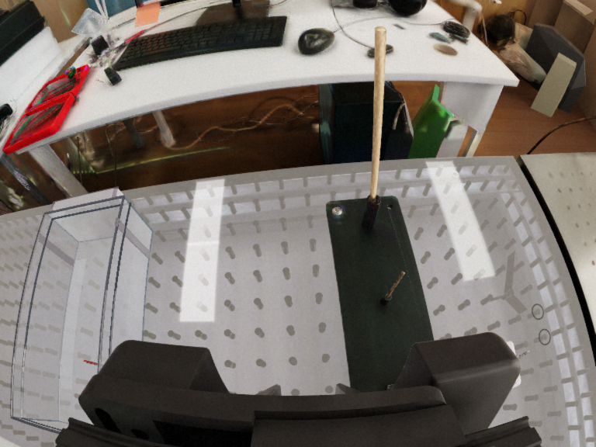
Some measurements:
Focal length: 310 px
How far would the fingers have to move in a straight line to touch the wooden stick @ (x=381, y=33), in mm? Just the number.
185
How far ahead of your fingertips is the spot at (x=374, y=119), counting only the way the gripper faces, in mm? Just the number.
74
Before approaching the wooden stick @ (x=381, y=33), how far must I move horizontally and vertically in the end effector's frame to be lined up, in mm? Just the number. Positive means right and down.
[35, -177]
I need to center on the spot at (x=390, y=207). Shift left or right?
right
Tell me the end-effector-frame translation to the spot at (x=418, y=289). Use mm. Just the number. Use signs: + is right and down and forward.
[91, -5, 94]
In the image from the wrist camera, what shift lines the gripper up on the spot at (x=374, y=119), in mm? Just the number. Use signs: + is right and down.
[39, -133]
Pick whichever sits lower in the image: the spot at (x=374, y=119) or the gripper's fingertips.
the gripper's fingertips
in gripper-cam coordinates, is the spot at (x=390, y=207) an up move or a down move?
up
